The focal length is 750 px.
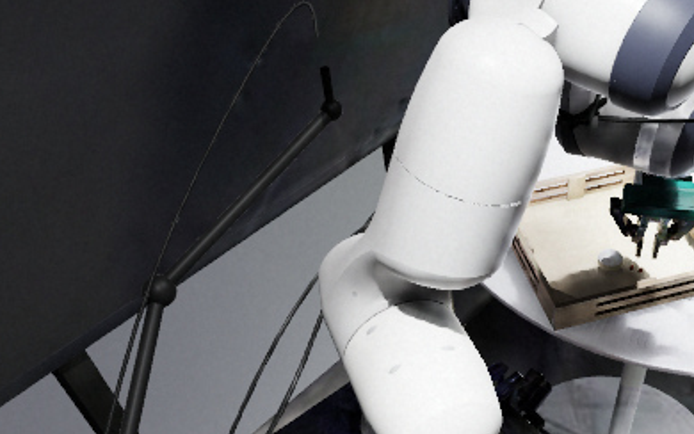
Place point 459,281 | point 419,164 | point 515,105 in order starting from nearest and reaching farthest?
point 515,105
point 419,164
point 459,281

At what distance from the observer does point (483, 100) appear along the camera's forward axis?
1.573 feet

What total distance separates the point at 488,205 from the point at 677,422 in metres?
1.850

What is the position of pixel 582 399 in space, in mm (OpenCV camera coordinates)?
(709, 547, 2153)

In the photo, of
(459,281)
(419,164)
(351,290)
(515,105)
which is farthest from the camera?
(351,290)

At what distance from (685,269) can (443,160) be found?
786 mm

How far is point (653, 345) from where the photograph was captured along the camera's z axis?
3.370ft

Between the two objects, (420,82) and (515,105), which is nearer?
(515,105)

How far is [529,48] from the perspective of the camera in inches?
18.97

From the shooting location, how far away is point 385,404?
582 millimetres

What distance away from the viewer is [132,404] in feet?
3.235

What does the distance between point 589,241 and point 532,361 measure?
3.912ft

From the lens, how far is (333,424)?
1.059 m

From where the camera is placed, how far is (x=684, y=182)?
3.111ft

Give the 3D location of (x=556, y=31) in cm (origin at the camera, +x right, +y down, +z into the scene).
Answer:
(14.4, -12.7, 50.3)

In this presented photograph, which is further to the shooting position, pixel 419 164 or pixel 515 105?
pixel 419 164

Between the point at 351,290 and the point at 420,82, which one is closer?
the point at 420,82

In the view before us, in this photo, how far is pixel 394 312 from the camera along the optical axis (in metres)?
0.625

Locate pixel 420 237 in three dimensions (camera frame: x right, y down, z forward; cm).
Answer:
(5.5, 1.5, 53.9)

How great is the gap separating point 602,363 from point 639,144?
157.4 centimetres

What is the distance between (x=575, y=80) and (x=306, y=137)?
623 millimetres

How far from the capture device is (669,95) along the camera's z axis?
488mm

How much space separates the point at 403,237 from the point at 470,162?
84 millimetres
